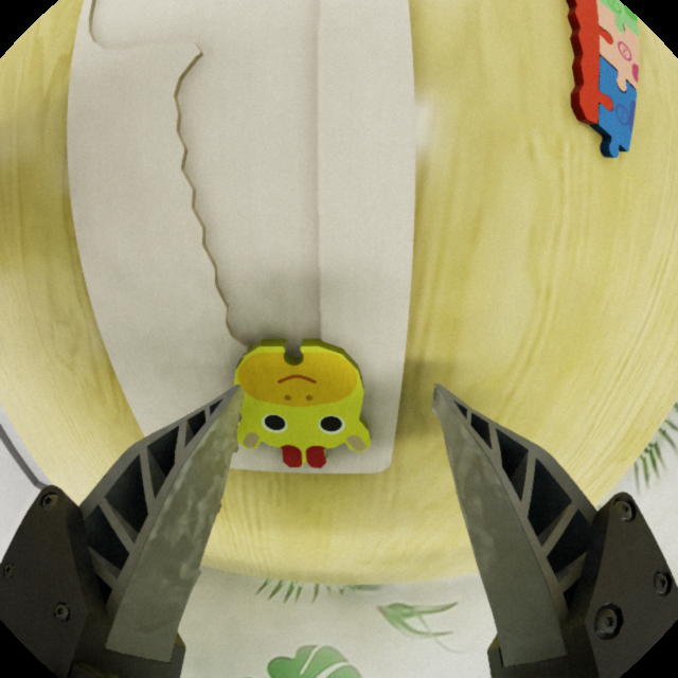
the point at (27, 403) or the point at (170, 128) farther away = point at (27, 403)
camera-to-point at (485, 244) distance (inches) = 3.9
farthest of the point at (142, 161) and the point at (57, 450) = point at (57, 450)
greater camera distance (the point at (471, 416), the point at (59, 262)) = point at (59, 262)
